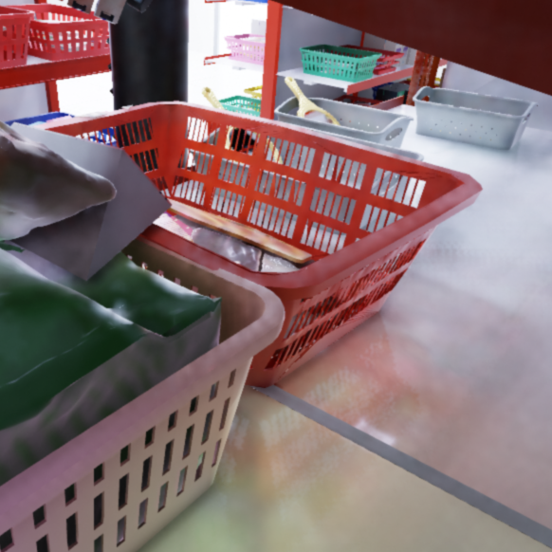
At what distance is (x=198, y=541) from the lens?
0.996 feet

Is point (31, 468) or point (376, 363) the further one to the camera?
point (376, 363)

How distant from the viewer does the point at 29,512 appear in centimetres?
18.1

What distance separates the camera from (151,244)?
1.121ft

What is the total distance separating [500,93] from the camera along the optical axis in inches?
49.37

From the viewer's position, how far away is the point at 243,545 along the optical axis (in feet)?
1.00

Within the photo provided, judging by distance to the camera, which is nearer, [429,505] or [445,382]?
[429,505]

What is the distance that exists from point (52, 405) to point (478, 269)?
1.691ft

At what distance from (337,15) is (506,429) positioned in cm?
29.1

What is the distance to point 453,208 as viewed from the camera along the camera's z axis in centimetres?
44.3

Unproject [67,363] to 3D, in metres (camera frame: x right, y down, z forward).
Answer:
(-0.078, 0.033, 0.209)

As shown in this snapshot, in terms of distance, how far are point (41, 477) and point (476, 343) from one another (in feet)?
1.32

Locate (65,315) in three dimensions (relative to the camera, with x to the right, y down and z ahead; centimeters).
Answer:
(-8.7, 1.6, 23.0)

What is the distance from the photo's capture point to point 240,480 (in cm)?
34.4

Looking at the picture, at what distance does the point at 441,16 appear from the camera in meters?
0.26

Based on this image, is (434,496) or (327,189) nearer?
(434,496)

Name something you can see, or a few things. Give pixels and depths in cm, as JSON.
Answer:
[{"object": "red basket", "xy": [411, 236], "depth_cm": 40.0}, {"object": "wooden comb", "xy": [263, 242], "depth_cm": 55.2}, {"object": "crumpled packet", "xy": [15, 191], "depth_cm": 27.1}, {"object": "gray basket", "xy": [501, 117], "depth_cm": 99.7}]
